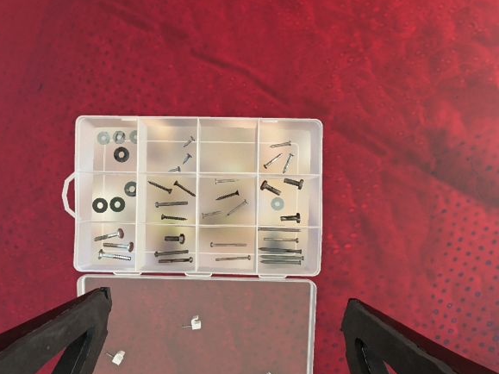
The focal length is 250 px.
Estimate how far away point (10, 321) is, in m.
0.271
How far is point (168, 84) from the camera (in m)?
0.267
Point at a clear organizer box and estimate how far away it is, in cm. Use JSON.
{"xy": [172, 365], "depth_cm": 26.1}
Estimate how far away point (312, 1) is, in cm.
26.4
